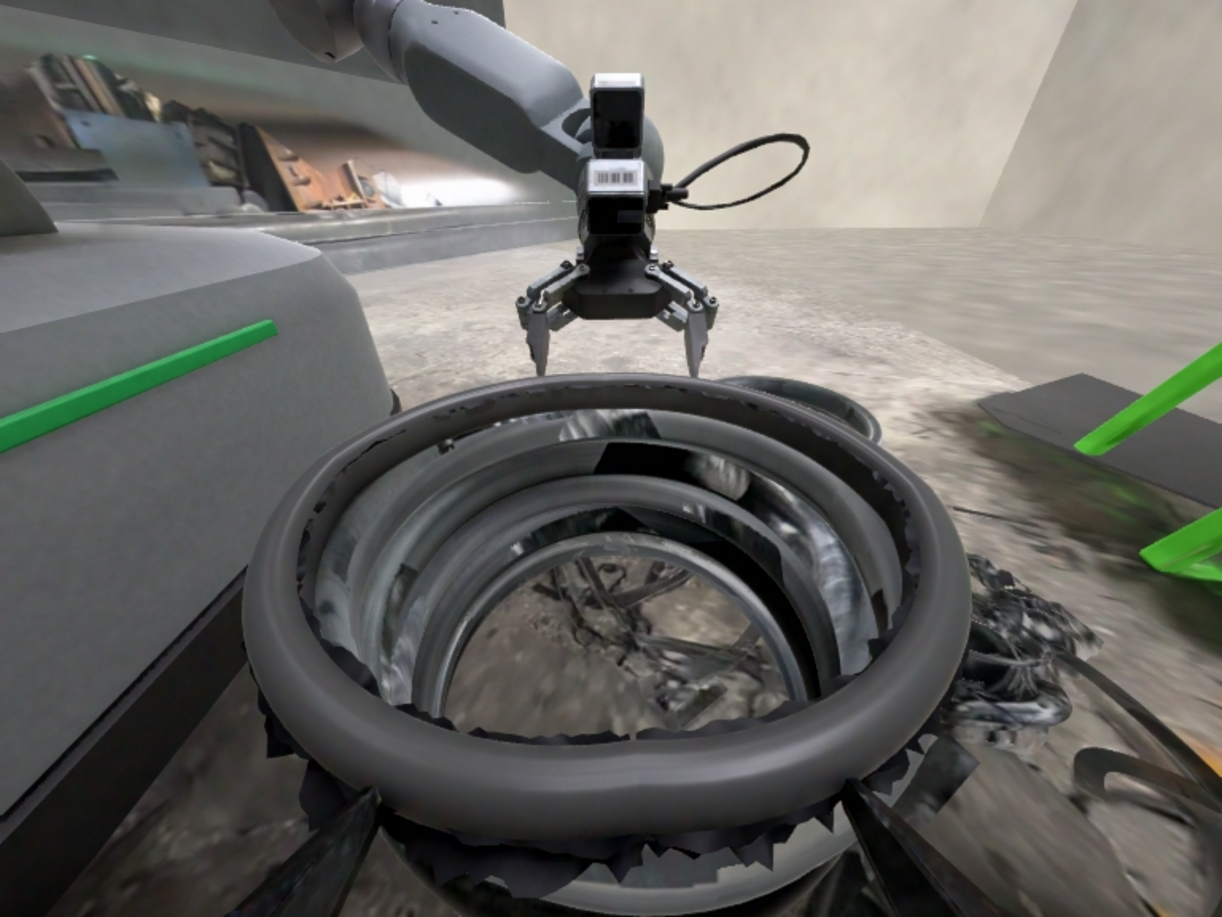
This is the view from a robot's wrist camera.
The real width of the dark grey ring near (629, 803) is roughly 20.3 centimetres.
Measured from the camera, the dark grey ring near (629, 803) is 8.1 centimetres away.
